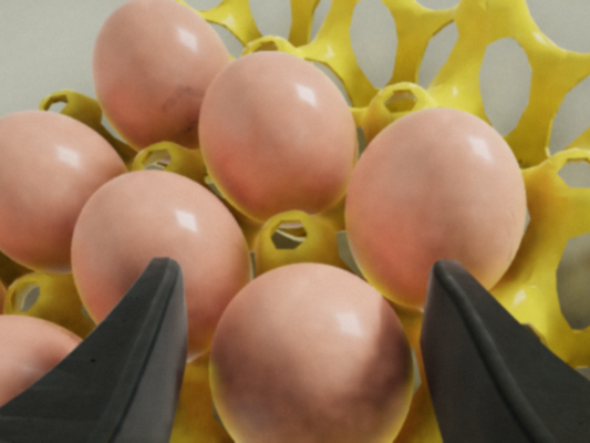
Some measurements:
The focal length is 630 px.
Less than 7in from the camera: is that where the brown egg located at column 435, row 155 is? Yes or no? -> yes
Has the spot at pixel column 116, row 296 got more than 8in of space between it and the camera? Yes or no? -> no
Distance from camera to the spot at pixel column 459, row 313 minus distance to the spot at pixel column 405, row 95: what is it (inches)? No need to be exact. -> -3
